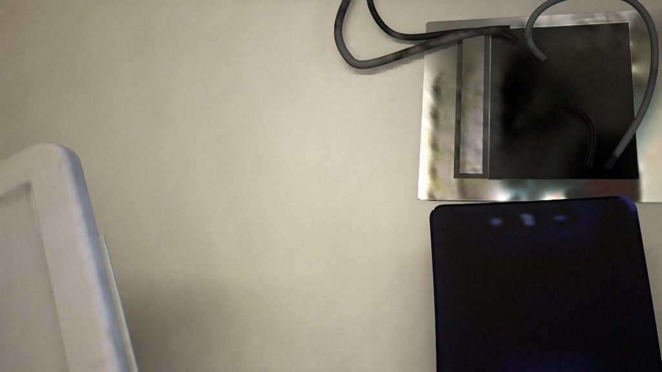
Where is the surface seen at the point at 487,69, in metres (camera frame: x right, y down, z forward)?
(0.116, -0.087, 0.470)

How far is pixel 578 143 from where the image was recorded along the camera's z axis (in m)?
0.438

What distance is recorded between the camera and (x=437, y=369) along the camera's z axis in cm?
35.0

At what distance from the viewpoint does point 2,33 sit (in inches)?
23.79

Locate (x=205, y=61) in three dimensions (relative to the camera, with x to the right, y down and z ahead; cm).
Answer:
(-10.7, -10.6, 53.7)

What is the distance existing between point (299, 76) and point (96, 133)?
7.23 inches

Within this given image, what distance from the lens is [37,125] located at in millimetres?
559

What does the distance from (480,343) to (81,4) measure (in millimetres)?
474

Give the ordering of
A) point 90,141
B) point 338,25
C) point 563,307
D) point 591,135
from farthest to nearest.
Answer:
point 90,141, point 338,25, point 591,135, point 563,307

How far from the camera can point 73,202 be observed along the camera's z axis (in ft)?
1.061

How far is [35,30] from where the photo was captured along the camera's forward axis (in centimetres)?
59.5

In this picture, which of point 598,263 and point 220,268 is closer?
point 598,263

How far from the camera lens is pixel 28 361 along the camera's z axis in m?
0.306

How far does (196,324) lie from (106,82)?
9.22 inches

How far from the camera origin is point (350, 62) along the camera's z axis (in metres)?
0.490

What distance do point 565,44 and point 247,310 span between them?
303 mm

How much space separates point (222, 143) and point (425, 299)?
203 millimetres

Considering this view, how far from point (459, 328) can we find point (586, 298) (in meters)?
0.069

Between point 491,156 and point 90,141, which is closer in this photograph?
point 491,156

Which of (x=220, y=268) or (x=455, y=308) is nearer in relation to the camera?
(x=455, y=308)

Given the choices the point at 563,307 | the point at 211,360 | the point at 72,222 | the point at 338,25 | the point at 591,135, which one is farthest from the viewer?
the point at 338,25

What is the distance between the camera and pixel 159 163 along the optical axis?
516 mm

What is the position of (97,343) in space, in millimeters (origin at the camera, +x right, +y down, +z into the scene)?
(-108, 74, 294)
